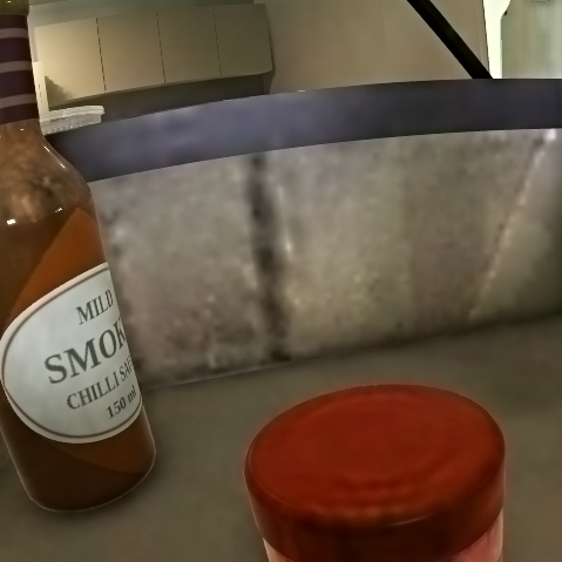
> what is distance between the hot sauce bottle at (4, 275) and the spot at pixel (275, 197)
0.121 metres.
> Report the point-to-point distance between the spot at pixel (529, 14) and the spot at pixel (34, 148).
0.417 metres.
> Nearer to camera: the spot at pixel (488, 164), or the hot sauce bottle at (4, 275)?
The hot sauce bottle at (4, 275).
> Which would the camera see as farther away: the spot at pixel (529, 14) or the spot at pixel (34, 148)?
The spot at pixel (529, 14).
